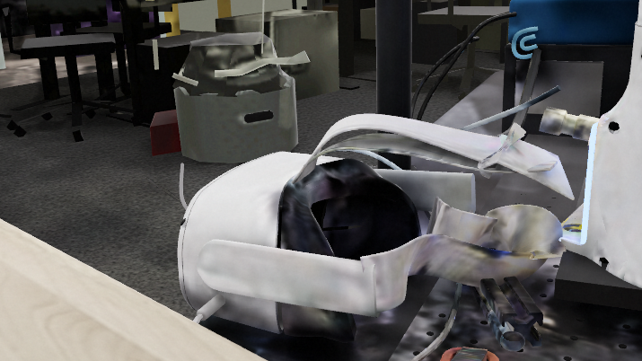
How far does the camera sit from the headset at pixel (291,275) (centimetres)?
The headset at pixel (291,275) sits about 42.9 centimetres away.
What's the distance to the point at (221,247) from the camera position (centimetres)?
About 45.1 centimetres.
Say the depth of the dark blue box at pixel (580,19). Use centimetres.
Looks like 84.6 centimetres.
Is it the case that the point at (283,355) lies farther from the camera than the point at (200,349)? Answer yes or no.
Yes.
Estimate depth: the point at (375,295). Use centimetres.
Estimated at 40.9 centimetres.
